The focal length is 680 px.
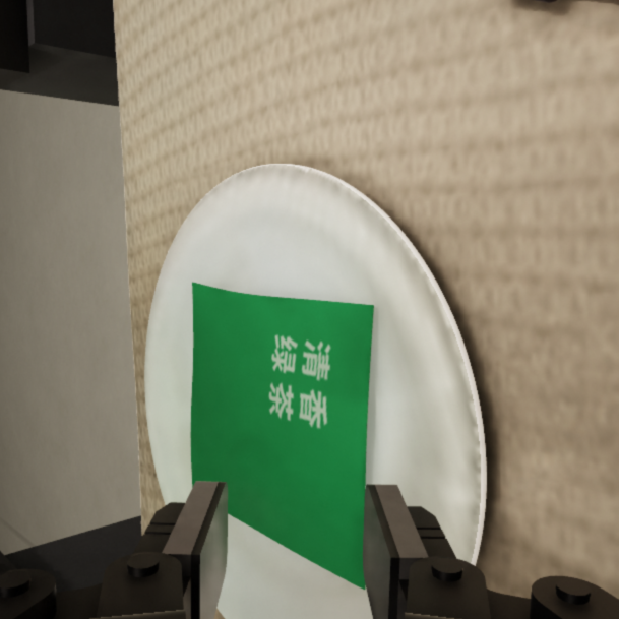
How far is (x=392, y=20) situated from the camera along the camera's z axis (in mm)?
186

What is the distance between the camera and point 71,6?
40.1cm

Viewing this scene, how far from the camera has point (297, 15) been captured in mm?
216

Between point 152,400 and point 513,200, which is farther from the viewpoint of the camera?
point 152,400

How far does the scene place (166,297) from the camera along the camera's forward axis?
27.5cm

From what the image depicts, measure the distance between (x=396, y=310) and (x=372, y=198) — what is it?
36 millimetres

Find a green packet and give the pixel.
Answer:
(274, 393)

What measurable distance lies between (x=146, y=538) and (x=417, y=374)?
0.267ft

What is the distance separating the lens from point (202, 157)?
0.262 metres

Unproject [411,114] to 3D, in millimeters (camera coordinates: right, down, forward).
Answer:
(28, -53, 184)

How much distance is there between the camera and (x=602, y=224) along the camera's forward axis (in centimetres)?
14.6

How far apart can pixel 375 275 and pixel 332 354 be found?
0.028 meters

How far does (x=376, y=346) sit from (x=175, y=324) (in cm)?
11.0

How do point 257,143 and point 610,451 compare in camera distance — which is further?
point 257,143

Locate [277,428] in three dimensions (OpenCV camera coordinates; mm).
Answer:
(-10, 39, 219)

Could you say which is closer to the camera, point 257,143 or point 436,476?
point 436,476

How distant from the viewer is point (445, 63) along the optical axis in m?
0.174

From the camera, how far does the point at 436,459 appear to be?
0.174m
